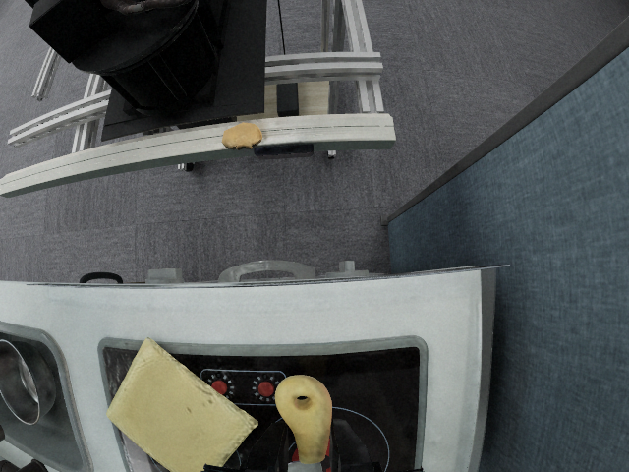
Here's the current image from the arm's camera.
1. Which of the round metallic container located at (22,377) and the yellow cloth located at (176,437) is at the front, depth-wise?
The yellow cloth
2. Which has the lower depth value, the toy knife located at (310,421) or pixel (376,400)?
The toy knife located at (310,421)
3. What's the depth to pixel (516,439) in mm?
230 millimeters
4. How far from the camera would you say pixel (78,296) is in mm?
219 millimeters
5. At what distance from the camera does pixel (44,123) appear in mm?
237 millimeters
